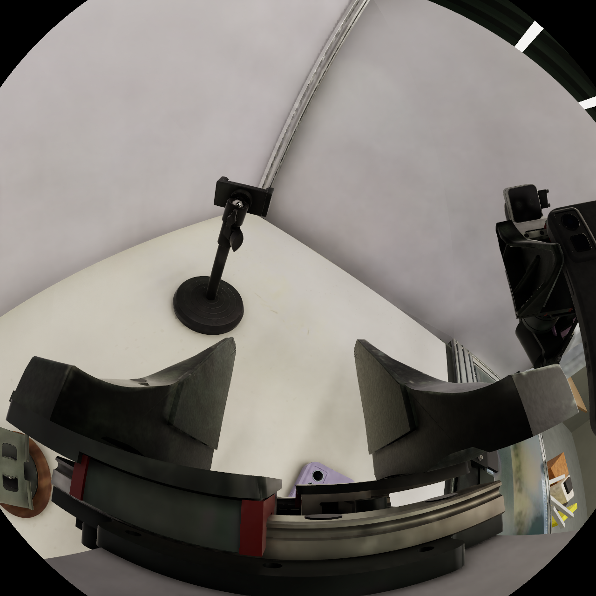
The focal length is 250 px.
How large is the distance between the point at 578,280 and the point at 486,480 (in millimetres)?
486

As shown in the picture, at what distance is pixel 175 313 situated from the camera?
1.104 ft

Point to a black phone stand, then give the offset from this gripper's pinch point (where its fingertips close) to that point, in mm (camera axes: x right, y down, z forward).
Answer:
[211, 310], offset (-123, -2, 210)

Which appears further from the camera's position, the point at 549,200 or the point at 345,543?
the point at 549,200

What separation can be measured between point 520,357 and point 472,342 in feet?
0.655

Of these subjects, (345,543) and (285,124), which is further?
(285,124)

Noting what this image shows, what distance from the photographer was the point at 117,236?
13.54 inches

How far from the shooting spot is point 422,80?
39.0cm

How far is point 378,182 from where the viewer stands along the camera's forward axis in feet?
1.859

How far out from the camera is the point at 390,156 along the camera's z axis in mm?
522

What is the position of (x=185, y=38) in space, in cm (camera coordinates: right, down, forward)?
(-15.7, -36.2, 19.0)

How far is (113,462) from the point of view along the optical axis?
0.023m

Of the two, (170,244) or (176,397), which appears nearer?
(176,397)

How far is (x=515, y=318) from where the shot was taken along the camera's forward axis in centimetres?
53.7

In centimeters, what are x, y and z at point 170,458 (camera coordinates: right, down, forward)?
(-4.4, 5.6, 6.7)

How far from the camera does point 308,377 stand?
0.362 metres

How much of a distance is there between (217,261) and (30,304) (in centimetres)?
30.6

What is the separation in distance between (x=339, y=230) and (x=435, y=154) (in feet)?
1.087
